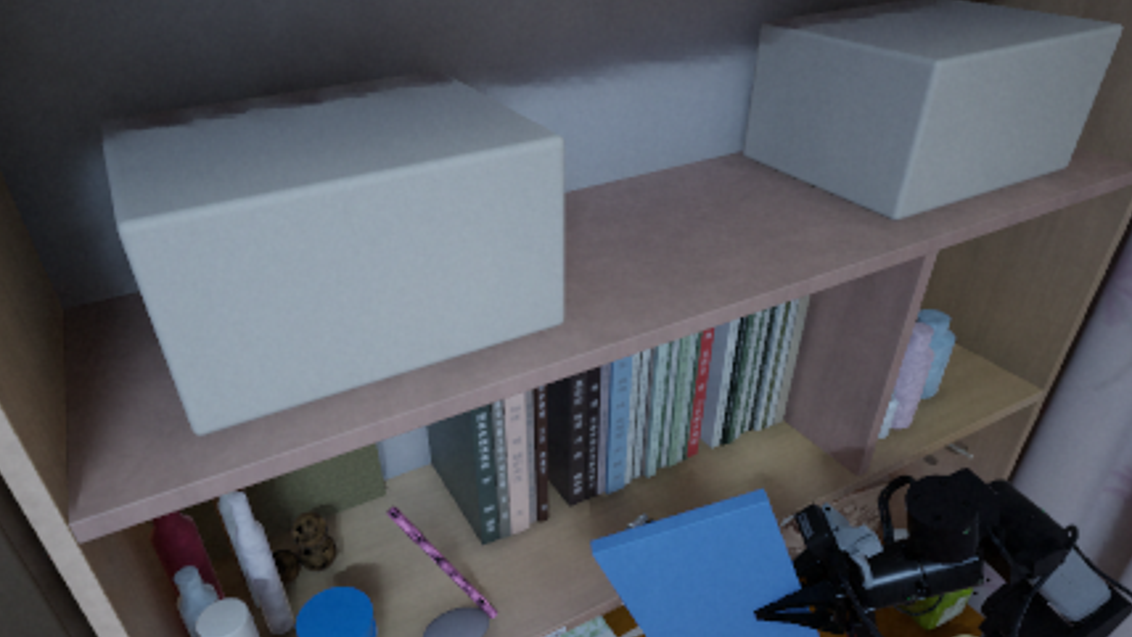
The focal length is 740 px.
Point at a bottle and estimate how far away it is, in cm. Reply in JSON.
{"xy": [273, 590], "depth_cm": 73.7}
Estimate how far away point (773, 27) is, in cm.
84.4
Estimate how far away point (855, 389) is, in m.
0.904
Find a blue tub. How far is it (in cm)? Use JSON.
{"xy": [321, 622], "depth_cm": 69.9}
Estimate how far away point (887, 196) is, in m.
0.776
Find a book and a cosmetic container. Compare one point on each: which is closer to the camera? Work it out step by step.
Book: pixel (665, 572), depth ≈ 68.4 cm
Cosmetic container: pixel (231, 627), depth ≈ 60.5 cm
Depths: 60.5 < 68.4
Answer: cosmetic container
